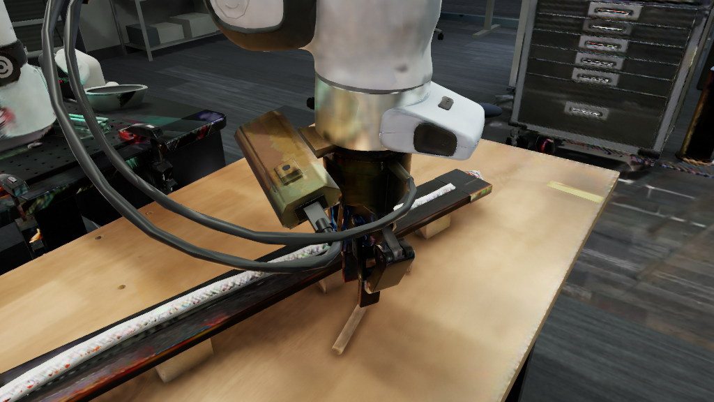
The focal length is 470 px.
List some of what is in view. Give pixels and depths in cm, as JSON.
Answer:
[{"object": "white strip", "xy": [97, 345], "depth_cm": 41.9}, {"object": "wooden mallet", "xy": [342, 337], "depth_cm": 50.0}]

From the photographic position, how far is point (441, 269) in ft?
2.015

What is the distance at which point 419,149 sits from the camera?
0.338m

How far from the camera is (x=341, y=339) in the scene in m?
0.498

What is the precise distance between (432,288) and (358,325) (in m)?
0.110

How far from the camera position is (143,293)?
1.903 ft

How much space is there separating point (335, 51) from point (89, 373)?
13.46 inches

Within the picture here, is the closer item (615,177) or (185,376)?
(185,376)

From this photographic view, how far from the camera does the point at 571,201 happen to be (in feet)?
2.476

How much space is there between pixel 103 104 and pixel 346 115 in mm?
857

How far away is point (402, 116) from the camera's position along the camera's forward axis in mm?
326

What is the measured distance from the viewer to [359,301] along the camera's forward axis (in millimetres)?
458

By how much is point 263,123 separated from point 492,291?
357 millimetres

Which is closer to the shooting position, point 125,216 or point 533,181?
point 125,216

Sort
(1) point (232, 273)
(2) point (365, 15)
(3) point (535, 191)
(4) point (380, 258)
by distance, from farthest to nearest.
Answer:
(3) point (535, 191)
(1) point (232, 273)
(4) point (380, 258)
(2) point (365, 15)

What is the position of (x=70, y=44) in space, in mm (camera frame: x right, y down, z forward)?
(-152, -83, 250)

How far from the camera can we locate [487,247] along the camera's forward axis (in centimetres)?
65.3

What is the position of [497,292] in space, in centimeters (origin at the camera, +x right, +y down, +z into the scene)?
(17.2, 11.2, 57.5)
